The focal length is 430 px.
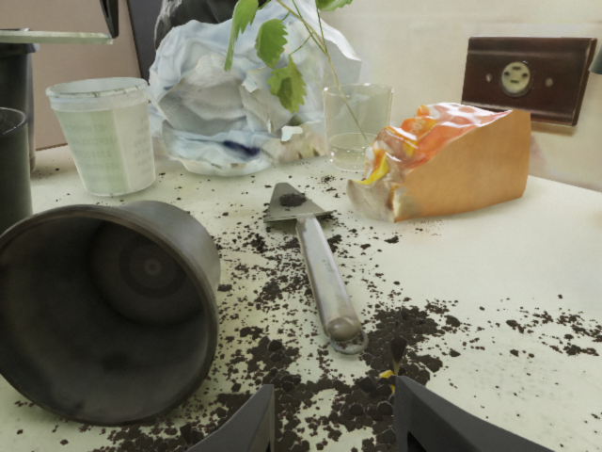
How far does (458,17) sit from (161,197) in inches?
14.62

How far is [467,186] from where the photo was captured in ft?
1.187

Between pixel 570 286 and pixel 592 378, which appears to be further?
pixel 570 286

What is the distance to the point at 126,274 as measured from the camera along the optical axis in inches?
9.76

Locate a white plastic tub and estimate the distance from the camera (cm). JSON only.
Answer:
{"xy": [123, 132], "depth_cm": 41.8}

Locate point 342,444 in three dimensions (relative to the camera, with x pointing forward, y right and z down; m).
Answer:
(0.185, 0.018, 0.095)

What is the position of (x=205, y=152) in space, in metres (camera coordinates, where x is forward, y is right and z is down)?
(0.469, -0.105, -0.081)

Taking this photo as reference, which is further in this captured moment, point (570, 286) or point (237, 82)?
point (237, 82)

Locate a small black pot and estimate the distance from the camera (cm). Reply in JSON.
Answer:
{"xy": [93, 309], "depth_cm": 24.3}

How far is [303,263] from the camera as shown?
317 millimetres

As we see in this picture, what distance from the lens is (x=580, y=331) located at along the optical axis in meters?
0.243

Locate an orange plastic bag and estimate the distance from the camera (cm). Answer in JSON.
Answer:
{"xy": [472, 154], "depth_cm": 33.9}

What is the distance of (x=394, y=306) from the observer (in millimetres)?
269

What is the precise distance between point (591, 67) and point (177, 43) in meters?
0.360

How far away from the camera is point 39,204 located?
16.92 inches

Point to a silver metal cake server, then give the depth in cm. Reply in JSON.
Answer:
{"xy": [331, 283], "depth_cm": 26.2}

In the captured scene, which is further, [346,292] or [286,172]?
[286,172]

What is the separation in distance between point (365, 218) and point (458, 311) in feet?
0.448

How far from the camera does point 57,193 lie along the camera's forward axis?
1.494ft

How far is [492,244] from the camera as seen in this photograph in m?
0.333

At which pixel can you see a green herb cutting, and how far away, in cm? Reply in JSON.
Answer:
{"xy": [286, 76], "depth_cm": 43.2}

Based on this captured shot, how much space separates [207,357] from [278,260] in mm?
143
